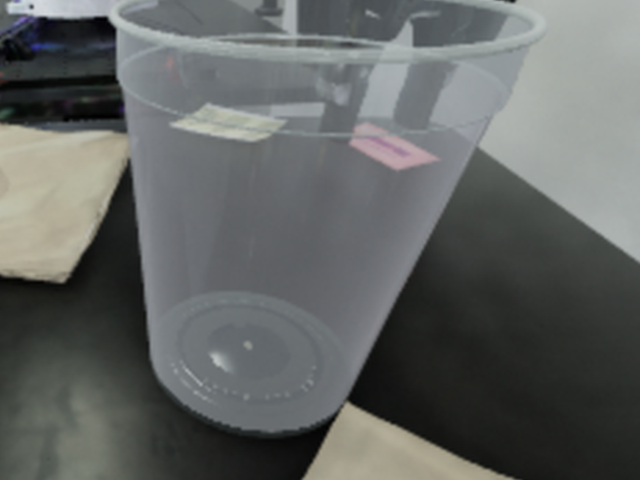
- How far into the scene is the clear cup at (270, 226), counting from the camera? Report lengths in centimetres. No need to be exact. Digits only.
= 11
- So how far away from us is the spot at pixel (120, 331) in this picture? Report lengths in centimetres. No need to be exact. Digits only.
= 18
- The spot at pixel (31, 206) — depth? Report lengths in centimetres. No need to be exact. Digits only.
= 23
